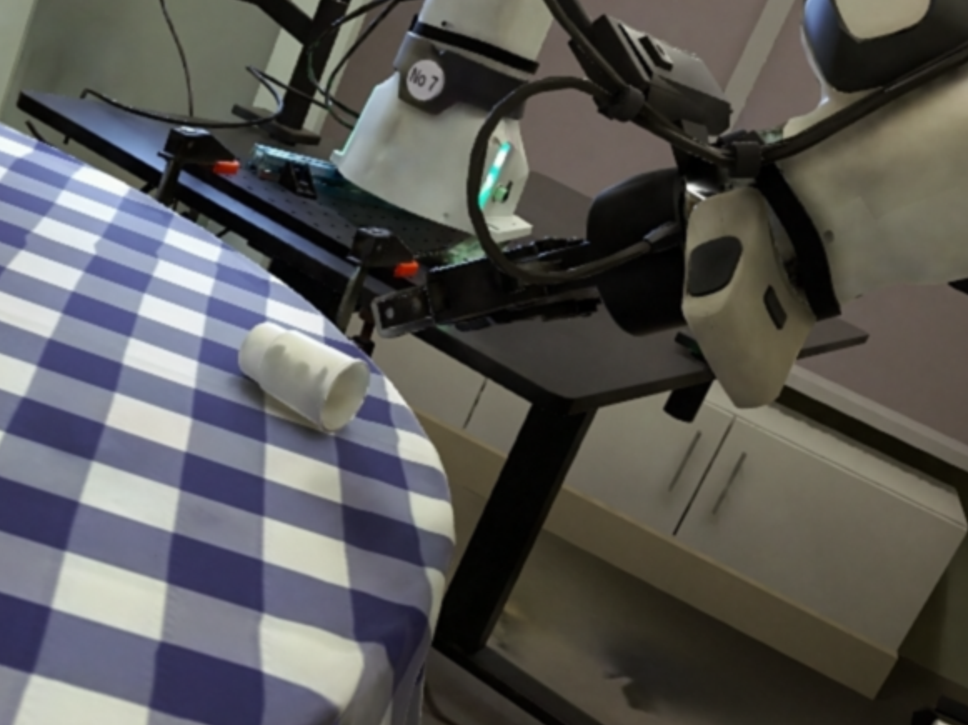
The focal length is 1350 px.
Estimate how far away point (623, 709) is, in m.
2.271
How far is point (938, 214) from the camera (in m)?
0.551
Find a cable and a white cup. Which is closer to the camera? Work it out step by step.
Cable: pixel (139, 112), depth ≈ 128.8 cm
White cup: pixel (317, 379), depth ≈ 73.6 cm
Depths: 73.6 < 128.8
Closer to the camera: white cup
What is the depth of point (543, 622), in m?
2.461
